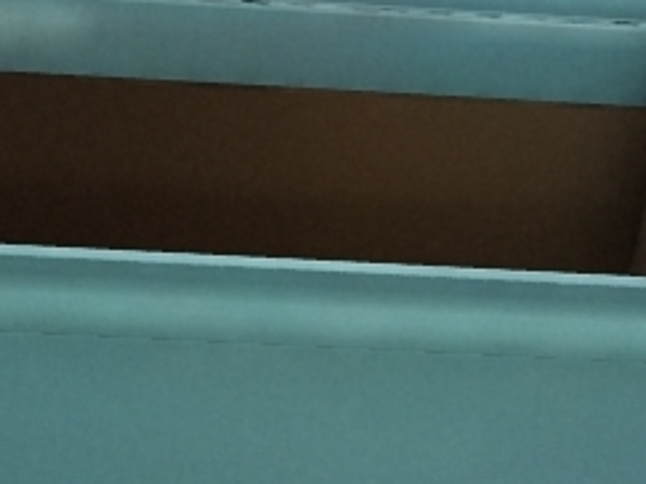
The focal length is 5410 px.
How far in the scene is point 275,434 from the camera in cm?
85.9

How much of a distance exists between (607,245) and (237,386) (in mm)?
108

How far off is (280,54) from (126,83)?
0.087 feet

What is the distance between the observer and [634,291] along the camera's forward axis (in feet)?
2.76

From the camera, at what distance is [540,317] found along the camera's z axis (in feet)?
2.77

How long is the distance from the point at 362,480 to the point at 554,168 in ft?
0.28

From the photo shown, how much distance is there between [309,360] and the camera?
84.9 centimetres

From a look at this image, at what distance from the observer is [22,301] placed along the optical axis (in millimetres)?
835

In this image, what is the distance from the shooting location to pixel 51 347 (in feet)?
2.77

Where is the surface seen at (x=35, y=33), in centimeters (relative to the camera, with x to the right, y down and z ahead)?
(-4.8, -3.5, 90.9)

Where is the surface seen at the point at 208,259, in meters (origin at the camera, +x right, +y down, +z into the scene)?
(-0.018, 0.003, 0.829)

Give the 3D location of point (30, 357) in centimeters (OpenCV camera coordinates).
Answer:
(-4.6, 1.8, 84.5)

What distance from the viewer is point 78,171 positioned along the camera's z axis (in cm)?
91.9

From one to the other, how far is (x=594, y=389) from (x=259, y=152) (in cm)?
9.2

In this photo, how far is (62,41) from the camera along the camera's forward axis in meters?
0.91

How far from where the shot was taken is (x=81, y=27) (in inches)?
35.79
